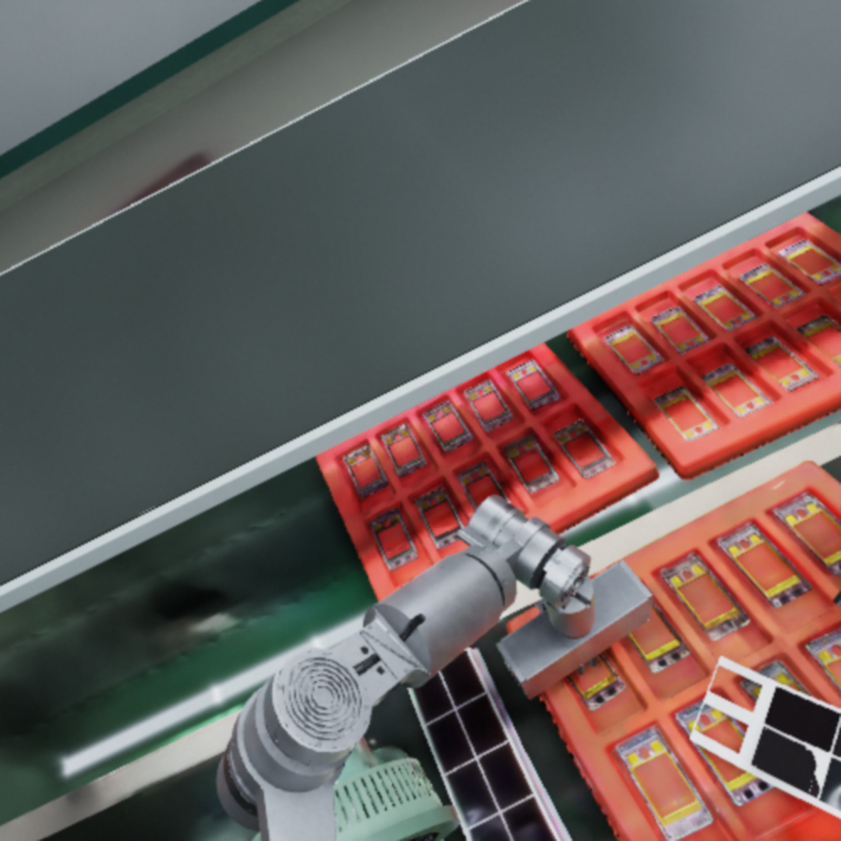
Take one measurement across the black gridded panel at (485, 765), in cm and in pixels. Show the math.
Actual span ≈ 8.8 cm
Endpoints: (446, 784), (516, 751)
Span in pixels = sqrt((516 - 446)^2 + (784 - 751)^2) = 77 px
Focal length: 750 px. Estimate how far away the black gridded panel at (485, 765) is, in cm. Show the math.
Depth = focal length * actual span / span in pixels = 750 * 8.8 / 77 = 85.7 cm
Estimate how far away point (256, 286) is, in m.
0.80
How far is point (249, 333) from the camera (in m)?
0.75
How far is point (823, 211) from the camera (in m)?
1.24
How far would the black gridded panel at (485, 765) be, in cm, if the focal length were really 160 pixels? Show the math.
Depth = focal length * actual span / span in pixels = 160 * 8.8 / 77 = 18.3 cm
